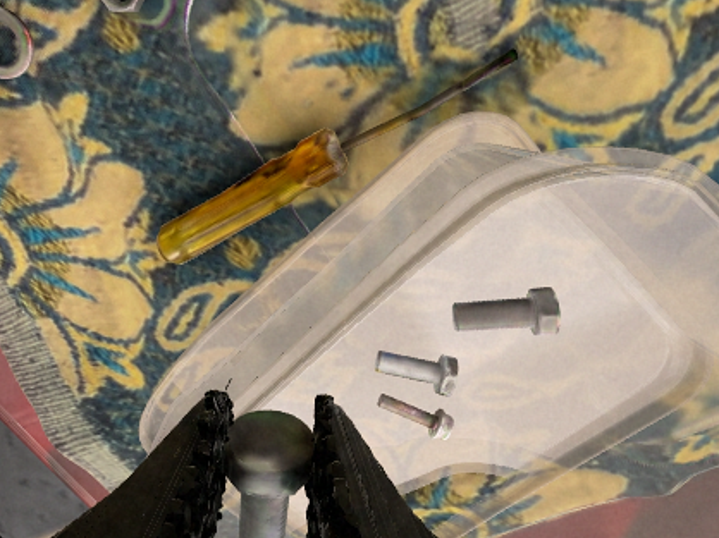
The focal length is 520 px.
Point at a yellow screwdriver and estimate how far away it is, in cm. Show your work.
Pixel: (186, 232)
Opposite edges: (323, 127), (347, 168)
Apparent size = √((347 − 323)² + (168 − 127)²) = 48 px
Actual size ≈ 1.7 cm
Depth = focal length × actual size / apparent size = 520 × 1.7 / 48 = 18.4 cm
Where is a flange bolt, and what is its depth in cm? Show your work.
Pixel: (441, 425)
Opposite edges: (387, 410), (451, 427)
Apparent size = √((451 − 387)² + (427 − 410)²) = 66 px
Actual size ≈ 2.9 cm
Depth = focal length × actual size / apparent size = 520 × 2.9 / 66 = 22.8 cm
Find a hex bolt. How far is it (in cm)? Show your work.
Pixel: (441, 368)
Opposite edges: (376, 358), (457, 378)
Apparent size = √((457 − 376)² + (378 − 358)²) = 83 px
Actual size ≈ 3.4 cm
Depth = focal length × actual size / apparent size = 520 × 3.4 / 83 = 21.3 cm
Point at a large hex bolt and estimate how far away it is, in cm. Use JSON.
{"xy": [503, 315], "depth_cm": 20.7}
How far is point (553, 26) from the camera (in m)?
0.181
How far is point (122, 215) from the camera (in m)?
0.215
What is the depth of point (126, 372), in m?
0.248
